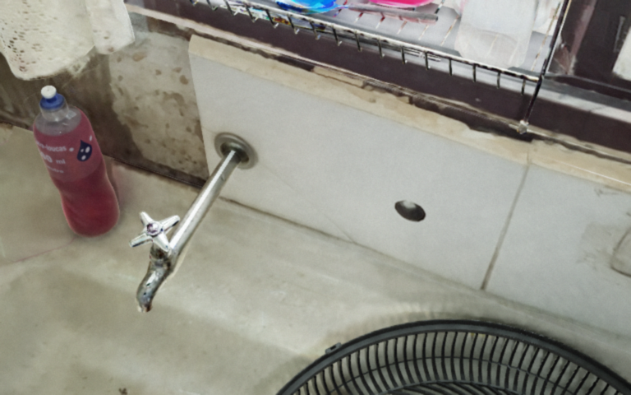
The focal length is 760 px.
Guess how far the pink detergent bottle located at <57, 146> is from the lens.
0.833m
Guess how far the black round fan guard located at <582, 360> is from the lens.
0.818m
Guess how far the silver tap handle located at <155, 232> is from the lens.
0.689m
Guess how far the spot at <338, 350> is from the lens.
0.818m
Guess how far the spot at <54, 117> is from the lens.
0.820m
Guess how far the spot at <324, 364> is from the lens.
0.812m
